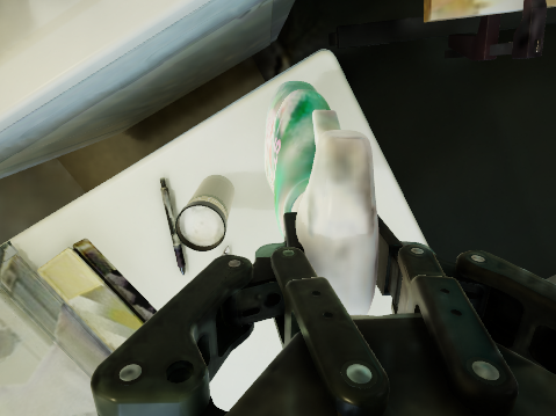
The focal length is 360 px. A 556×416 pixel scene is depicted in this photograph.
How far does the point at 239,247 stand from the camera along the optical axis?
503 mm

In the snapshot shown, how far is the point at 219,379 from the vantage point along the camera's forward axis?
58.1cm

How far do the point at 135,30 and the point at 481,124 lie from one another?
1.42 metres

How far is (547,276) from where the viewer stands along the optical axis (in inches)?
64.80

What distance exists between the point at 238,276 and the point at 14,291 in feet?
1.63

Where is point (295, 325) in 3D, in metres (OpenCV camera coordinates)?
(0.005, 0.033, 0.101)

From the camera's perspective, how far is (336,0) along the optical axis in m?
1.24

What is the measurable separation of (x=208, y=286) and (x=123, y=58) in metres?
0.37

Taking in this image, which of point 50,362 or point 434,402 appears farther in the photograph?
point 50,362

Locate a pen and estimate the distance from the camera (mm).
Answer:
(171, 213), 470 mm

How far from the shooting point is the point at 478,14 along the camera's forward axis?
19.92 inches

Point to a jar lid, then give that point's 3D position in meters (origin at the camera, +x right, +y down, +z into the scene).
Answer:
[190,224], at (-0.089, 0.017, 0.370)

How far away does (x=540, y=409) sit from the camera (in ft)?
0.23

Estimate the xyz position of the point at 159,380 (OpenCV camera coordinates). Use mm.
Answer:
(-24, 36, 75)

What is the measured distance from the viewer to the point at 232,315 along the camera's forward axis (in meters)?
0.12

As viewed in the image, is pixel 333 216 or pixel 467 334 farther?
pixel 333 216

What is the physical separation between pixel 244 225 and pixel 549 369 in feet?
1.34

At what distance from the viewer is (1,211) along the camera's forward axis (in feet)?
3.45

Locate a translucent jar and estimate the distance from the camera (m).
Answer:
[217, 195], 0.392 m

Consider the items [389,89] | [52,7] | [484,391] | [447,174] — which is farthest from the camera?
[447,174]
